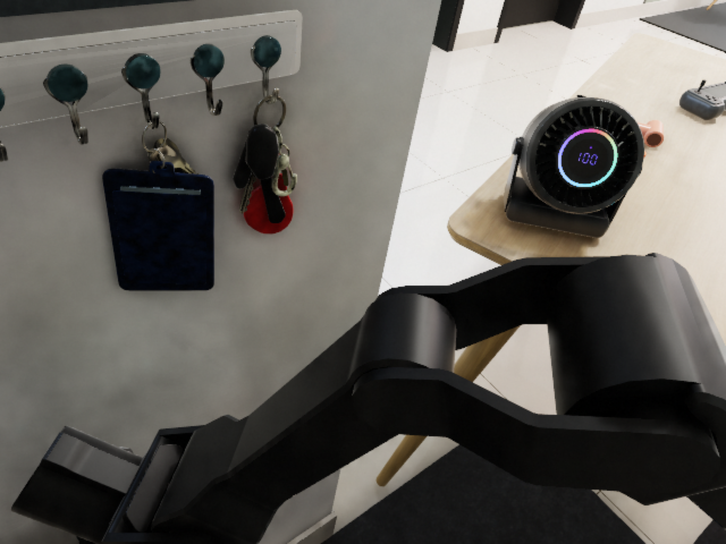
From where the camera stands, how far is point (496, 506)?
1.283m

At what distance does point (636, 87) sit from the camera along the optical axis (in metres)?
1.263

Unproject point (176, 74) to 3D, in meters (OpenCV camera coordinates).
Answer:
(-0.121, -0.129, 0.359)

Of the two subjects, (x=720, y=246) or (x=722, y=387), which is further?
(x=720, y=246)

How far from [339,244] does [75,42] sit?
0.321m

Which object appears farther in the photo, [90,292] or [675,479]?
[90,292]

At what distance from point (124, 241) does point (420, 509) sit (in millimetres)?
1061

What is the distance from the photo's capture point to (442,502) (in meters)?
1.272

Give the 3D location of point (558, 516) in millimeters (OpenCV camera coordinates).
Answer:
(455, 568, 1284)

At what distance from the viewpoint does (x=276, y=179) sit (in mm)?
439

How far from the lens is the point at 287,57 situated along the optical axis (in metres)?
0.403

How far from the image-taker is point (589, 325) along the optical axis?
7.56 inches

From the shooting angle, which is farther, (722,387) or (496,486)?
(496,486)

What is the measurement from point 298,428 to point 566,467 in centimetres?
10.9

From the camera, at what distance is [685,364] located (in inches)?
6.62

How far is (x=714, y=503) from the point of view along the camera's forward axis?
0.221 m

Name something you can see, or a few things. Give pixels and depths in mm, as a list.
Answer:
- dark card holder [144,210]: 391 mm
- keys [277,207]: 467 mm
- round black fan [588,141]: 714 mm
- handheld controller [701,98]: 1158 mm

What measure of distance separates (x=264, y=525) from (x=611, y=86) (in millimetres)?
1262
